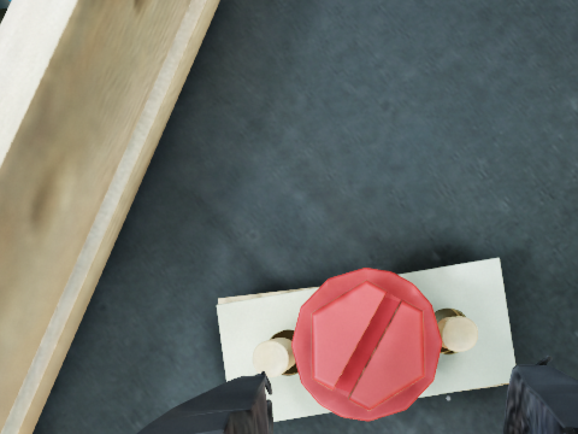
Q: How far into the scene is the toy screw, counting from the camera?
[a] 2 in
[b] 12 in
[c] 7 in
[d] 4 in
A: c
Q: In this image, is the toy screw narrower than 0.6 in?
[a] No
[b] Yes
A: a
